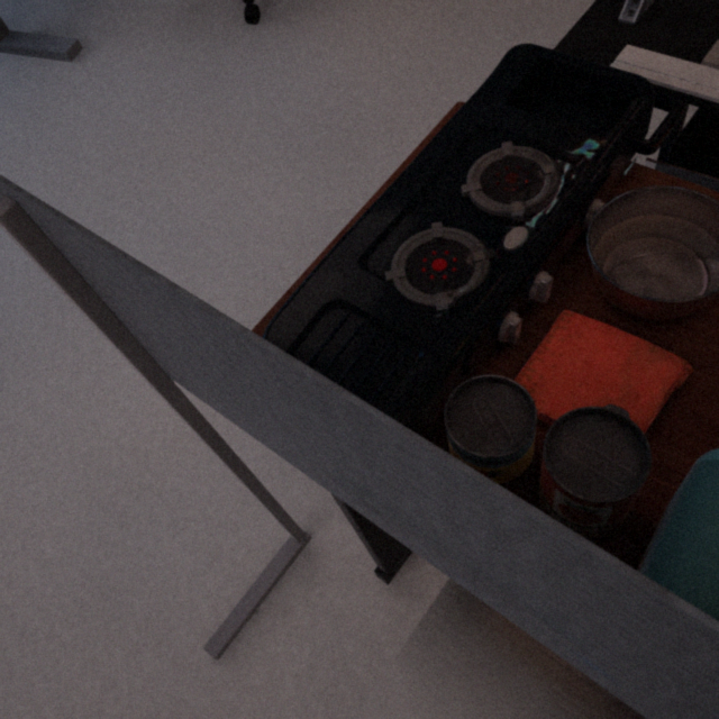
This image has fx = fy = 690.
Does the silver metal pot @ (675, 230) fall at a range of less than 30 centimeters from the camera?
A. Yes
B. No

B

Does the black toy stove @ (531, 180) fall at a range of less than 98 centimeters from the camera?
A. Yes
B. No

A

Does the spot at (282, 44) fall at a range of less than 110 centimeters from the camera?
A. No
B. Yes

A

